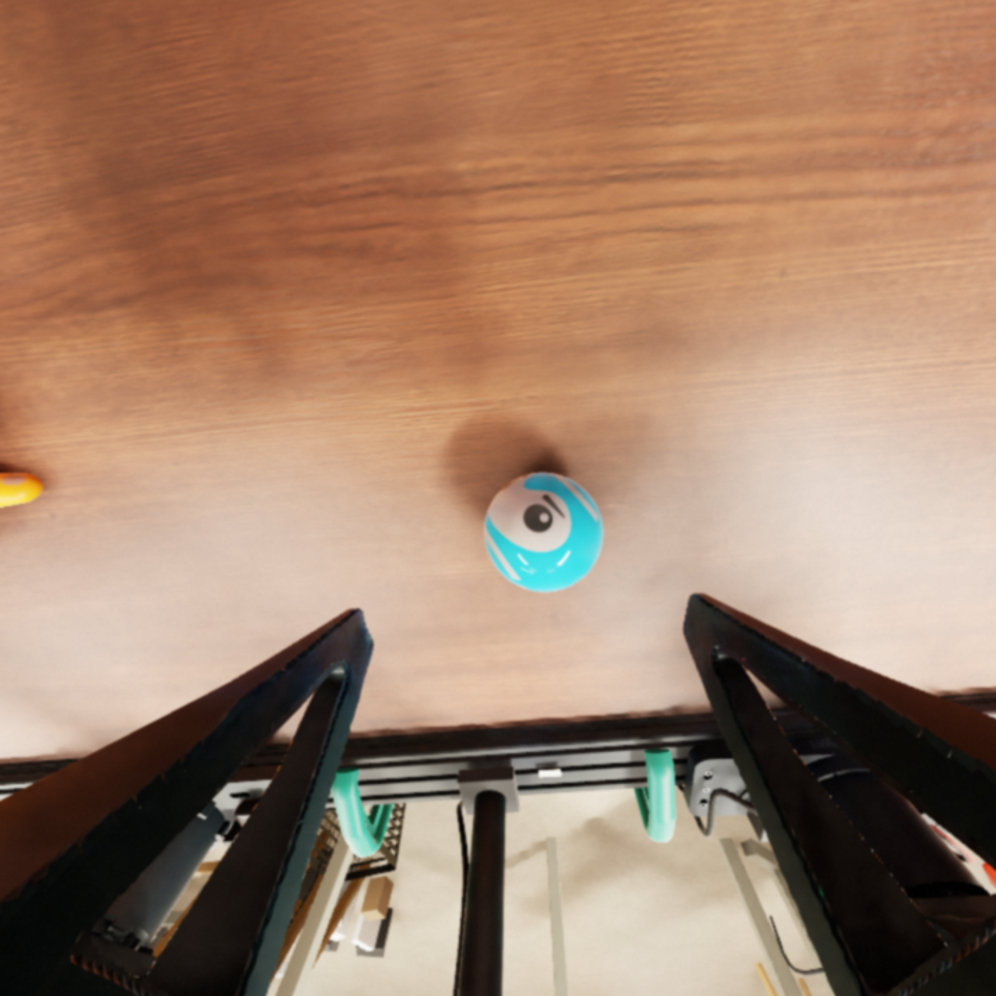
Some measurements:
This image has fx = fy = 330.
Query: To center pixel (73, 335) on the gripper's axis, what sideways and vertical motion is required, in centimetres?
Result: Move 22.1 cm left and 7.6 cm up.
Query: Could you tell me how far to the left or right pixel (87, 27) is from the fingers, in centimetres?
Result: Around 16.4 cm left.
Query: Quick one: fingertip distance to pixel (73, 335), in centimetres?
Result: The fingertips are 26.0 cm from pixel (73, 335).
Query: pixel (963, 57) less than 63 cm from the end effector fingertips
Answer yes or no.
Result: Yes.
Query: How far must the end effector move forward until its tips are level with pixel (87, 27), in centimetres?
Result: 11.7 cm.
